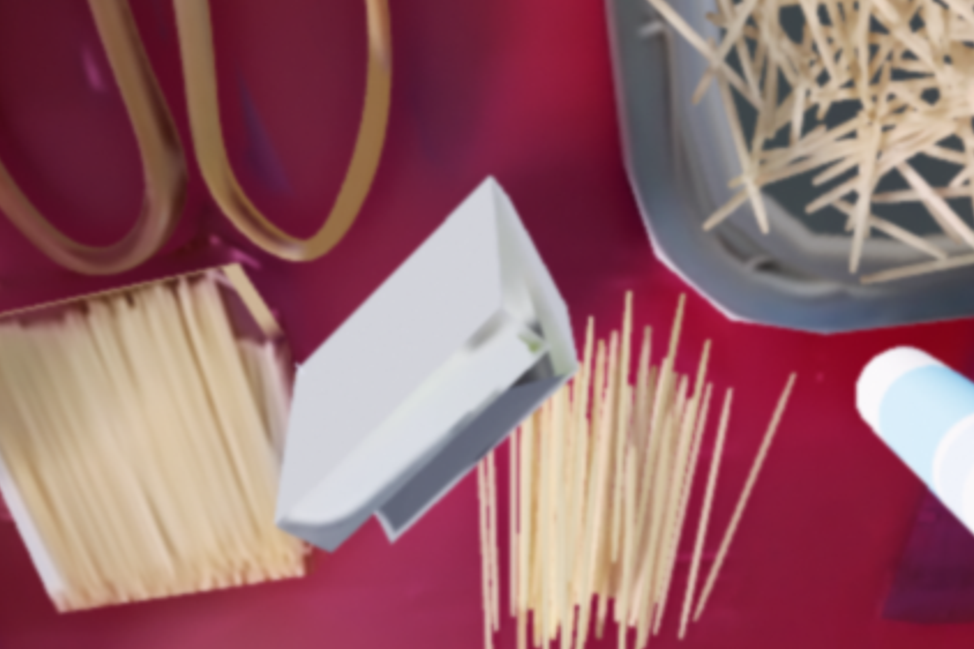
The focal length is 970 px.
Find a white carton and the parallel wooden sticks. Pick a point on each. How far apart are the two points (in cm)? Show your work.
White carton: at (416, 333), depth ≈ 11.8 cm
Parallel wooden sticks: at (165, 419), depth ≈ 21.9 cm
Difference across the image ≈ 7.7 cm
Depth difference = 21.9 − 11.8 = 10.1 cm
Straight-line distance = √(difference across the image² + depth difference²) = √(7.7² + 10.1²) = 12.7 cm
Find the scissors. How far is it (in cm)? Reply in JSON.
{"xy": [153, 236], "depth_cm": 21.0}
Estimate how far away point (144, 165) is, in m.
0.207
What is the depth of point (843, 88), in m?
0.202
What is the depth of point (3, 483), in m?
0.223
